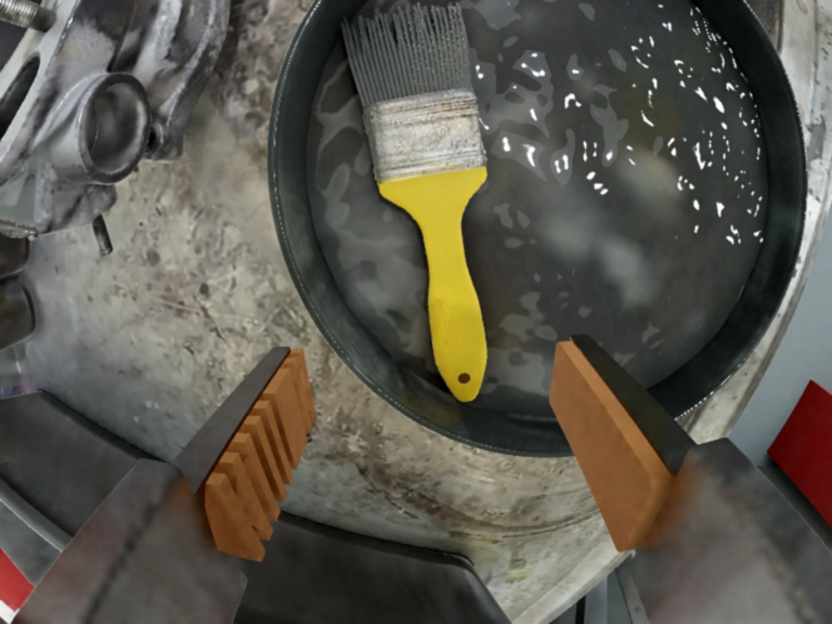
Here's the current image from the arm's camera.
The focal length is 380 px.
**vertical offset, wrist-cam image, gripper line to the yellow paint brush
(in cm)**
up 3.7

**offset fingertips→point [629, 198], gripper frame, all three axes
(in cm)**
right 9.8, up 3.4, forward 10.5

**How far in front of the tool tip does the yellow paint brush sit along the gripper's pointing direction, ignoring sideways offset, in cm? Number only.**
9.4

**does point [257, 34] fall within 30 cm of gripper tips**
Yes.

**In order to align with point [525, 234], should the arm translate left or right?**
right

